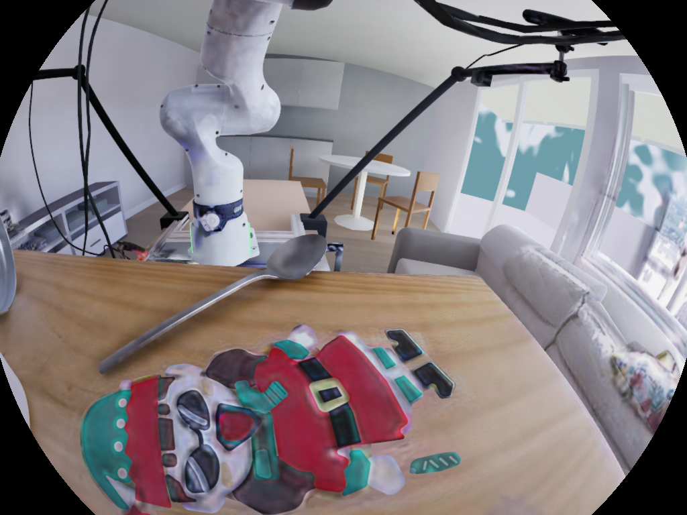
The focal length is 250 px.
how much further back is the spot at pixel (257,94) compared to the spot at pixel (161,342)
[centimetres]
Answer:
26.5
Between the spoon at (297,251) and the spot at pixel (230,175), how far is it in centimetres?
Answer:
35.6
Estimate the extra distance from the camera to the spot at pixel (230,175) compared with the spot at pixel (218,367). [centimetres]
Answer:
34.3
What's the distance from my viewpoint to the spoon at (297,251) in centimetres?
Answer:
17.5
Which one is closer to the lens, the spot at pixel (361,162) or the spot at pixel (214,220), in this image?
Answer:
spot at pixel (214,220)
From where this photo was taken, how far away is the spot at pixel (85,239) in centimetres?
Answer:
19.5
